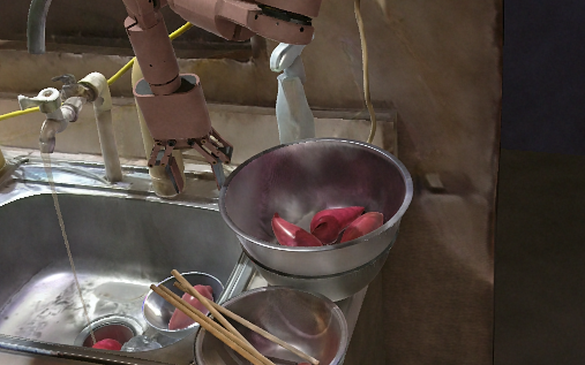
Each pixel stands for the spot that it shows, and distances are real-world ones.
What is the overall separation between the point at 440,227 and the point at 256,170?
0.392m

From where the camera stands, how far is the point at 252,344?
40.84 inches

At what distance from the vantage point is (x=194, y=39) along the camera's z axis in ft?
4.448

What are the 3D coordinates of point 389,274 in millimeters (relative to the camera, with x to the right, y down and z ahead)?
(174, 166, 1491)

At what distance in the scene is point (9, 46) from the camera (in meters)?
1.430

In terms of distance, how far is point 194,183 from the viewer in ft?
4.474

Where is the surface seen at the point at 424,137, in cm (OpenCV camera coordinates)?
(20.8, -7.1, 131.0)

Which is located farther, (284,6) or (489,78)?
(489,78)

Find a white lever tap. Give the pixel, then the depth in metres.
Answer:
(46, 136), 1.156 metres

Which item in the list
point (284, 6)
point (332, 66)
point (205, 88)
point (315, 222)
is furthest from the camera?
point (205, 88)

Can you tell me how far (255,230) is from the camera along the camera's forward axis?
1.135m

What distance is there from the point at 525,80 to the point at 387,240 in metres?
1.776

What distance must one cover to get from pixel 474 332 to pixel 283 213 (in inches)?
21.47

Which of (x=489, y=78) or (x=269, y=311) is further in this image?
(x=489, y=78)

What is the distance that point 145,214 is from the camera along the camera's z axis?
1.363 meters

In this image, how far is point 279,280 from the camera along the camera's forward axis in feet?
3.441

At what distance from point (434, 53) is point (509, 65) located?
1495 millimetres

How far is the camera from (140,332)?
1.331 metres
